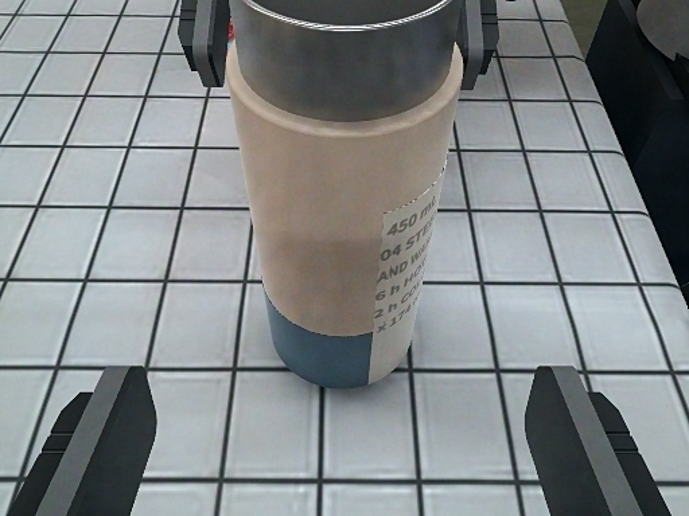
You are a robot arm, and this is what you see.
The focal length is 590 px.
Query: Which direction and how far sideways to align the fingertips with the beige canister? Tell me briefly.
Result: From here, 5 millimetres to the left.
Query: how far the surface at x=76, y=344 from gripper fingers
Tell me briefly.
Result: Something like 174 millimetres.
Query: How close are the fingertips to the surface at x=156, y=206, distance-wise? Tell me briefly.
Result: 212 millimetres in a straight line.
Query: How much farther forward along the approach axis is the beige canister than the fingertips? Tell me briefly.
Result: I'd say 36 millimetres.
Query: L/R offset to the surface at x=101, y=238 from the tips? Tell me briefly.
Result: About 123 millimetres to the left.
